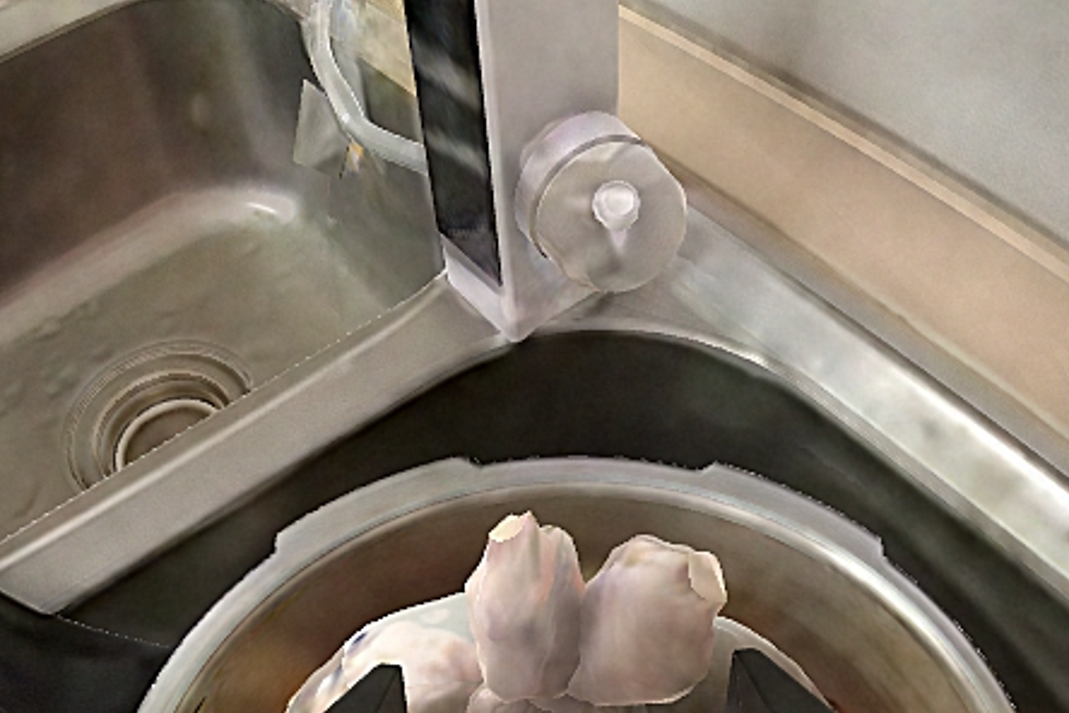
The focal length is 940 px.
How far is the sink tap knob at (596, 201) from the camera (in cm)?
27.6
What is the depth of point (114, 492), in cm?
27.7
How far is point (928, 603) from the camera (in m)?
0.26
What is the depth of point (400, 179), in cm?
47.2
